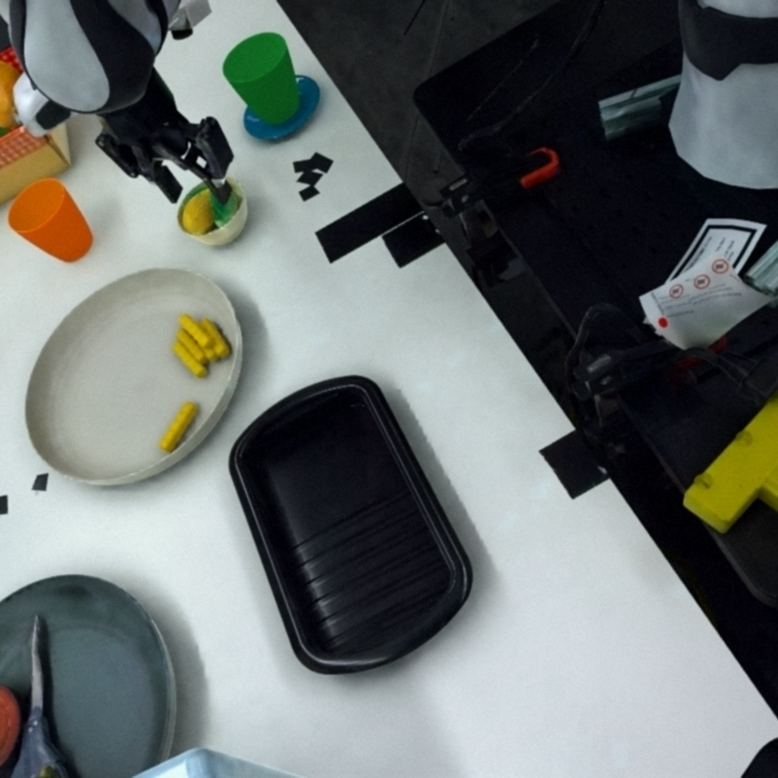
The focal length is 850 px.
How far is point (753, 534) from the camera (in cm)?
56.9
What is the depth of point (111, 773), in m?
0.70
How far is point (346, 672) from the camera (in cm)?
63.8
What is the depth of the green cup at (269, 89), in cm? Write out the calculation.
Actual size ~ 10.0 cm
Opposite edges: (245, 39), (285, 120)
Apparent size = sqrt((285 - 245)**2 + (120 - 39)**2) = 90 px
Depth = focal length * actual size / apparent size = 850 * 10.0 / 90 = 94.4 cm
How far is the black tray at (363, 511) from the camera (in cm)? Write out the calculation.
Actual size ~ 15.3 cm
Opposite edges: (263, 567), (429, 484)
Apparent size = sqrt((429 - 263)**2 + (567 - 484)**2) = 186 px
Depth = focal length * actual size / apparent size = 850 * 15.3 / 186 = 69.9 cm
